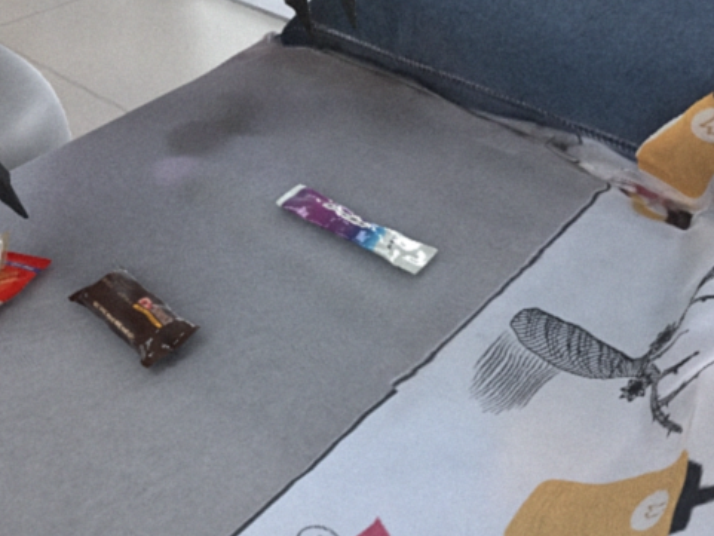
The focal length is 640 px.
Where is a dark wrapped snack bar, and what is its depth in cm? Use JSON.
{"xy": [118, 305], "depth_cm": 52.4}
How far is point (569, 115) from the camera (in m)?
0.675
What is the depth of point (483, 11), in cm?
67.1
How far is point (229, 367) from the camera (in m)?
0.502
